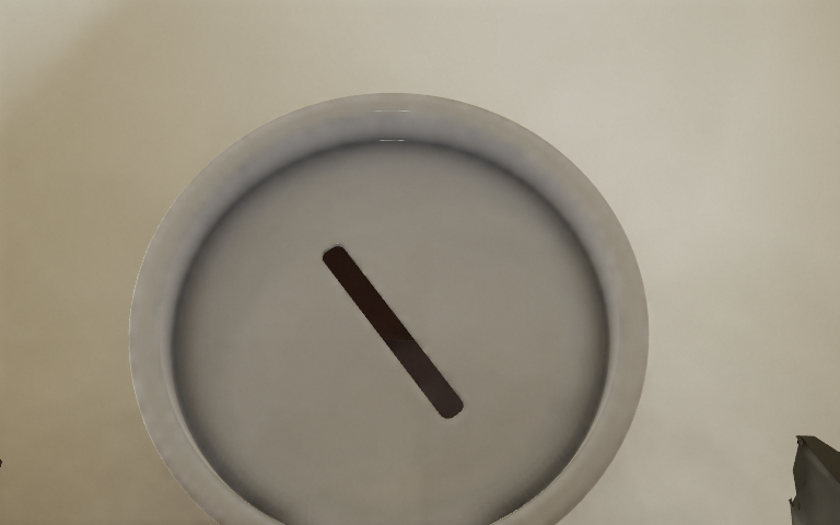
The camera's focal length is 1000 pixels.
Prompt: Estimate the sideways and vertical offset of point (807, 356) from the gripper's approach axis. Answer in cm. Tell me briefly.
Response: Move 10.0cm to the right and 6.3cm down.

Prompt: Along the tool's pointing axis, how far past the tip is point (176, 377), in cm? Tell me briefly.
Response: 3.6cm more.

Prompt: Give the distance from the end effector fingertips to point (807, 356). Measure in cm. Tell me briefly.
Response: I'd put it at 17.7cm.

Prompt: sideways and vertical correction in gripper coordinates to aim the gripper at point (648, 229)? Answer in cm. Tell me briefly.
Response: Move the gripper 6.3cm to the right and 4.0cm down.

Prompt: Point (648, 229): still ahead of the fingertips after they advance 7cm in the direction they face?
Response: yes

